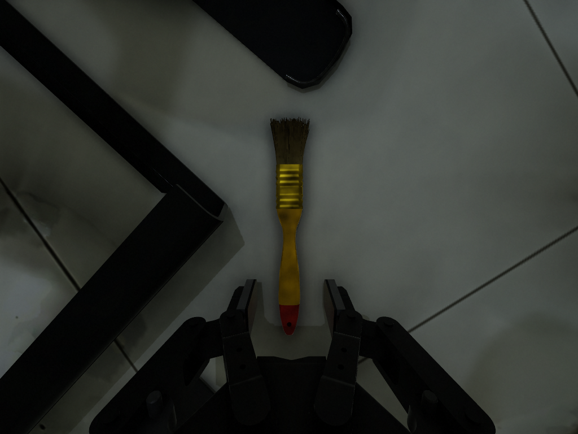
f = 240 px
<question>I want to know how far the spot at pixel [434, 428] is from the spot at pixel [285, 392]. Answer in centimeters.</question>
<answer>About 5.4 cm.</answer>
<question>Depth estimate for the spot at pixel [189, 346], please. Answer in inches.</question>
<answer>The camera is 4.5 in from the spot at pixel [189, 346].</answer>
